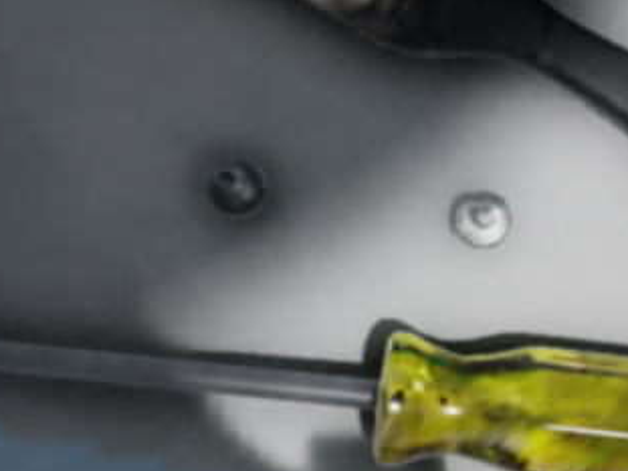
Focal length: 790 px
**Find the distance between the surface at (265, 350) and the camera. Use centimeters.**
15.5 centimeters

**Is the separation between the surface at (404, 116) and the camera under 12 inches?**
yes

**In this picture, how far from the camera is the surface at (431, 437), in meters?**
0.130 meters

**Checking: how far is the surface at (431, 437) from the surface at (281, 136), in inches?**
2.5 inches

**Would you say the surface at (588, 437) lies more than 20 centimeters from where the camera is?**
no

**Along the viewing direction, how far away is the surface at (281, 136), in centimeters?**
15.7 centimeters

